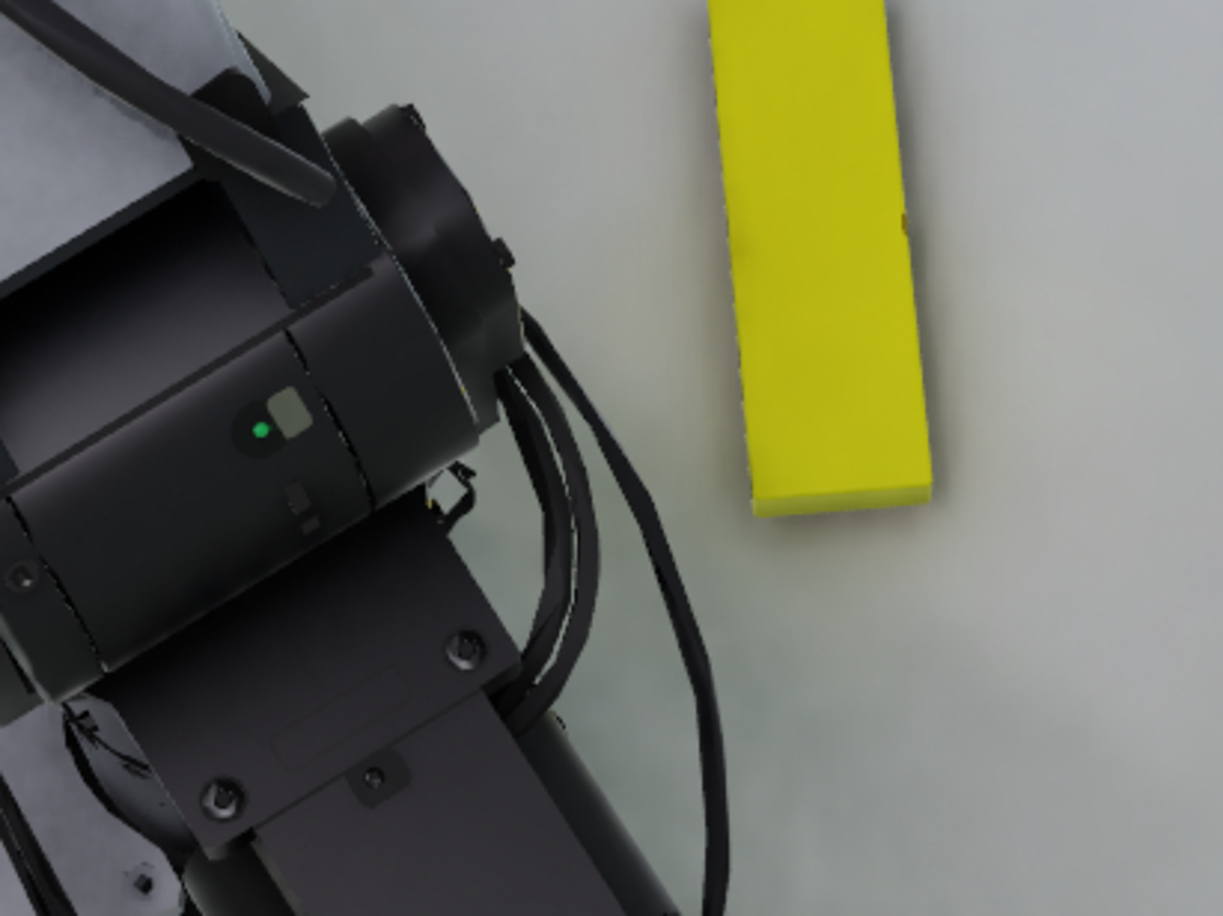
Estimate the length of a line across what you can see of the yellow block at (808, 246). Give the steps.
Real size ~ 3.1 cm
Edge pixels: (729, 254), (907, 237)
Size in pixels = sqrt((907 - 729)**2 + (254 - 237)**2) = 179 px
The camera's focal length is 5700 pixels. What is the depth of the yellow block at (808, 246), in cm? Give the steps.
Distance = focal length * real size / size in pixels = 5700 * 3.1 / 179 = 98.7 cm
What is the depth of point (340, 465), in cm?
72.5
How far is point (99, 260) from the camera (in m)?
0.720
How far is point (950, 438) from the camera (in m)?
1.000
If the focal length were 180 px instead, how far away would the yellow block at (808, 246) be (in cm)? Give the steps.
Distance = focal length * real size / size in pixels = 180 * 3.1 / 179 = 3.1 cm
